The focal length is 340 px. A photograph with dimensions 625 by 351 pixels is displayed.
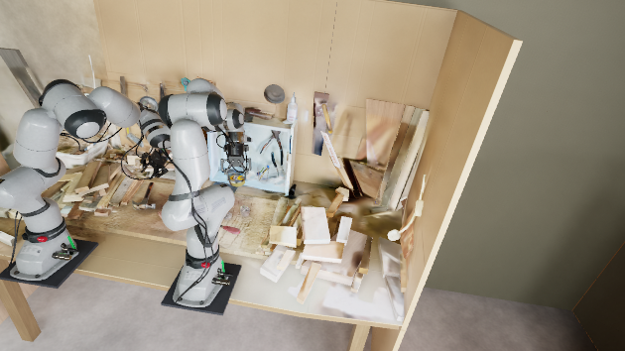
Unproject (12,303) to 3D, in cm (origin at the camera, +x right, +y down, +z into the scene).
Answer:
(-146.6, 62.7, 167.7)

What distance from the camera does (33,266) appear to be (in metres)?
1.243

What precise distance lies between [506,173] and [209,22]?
1.791 meters

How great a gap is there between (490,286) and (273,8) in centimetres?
225.9

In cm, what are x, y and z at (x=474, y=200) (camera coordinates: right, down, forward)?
(97.7, 15.2, 207.9)

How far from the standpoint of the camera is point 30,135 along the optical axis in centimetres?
104.2

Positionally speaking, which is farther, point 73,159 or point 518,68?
point 73,159

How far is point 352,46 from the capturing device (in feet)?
5.497

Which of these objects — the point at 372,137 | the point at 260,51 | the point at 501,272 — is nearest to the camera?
the point at 260,51

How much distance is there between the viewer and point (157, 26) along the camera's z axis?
67.74 inches

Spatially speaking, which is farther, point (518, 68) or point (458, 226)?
point (458, 226)

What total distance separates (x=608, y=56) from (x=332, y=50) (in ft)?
4.226

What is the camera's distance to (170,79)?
185.5 centimetres

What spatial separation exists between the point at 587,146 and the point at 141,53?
7.911 ft

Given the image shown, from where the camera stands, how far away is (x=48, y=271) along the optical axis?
50.22 inches

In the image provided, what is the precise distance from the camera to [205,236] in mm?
1174

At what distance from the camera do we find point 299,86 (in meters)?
1.803
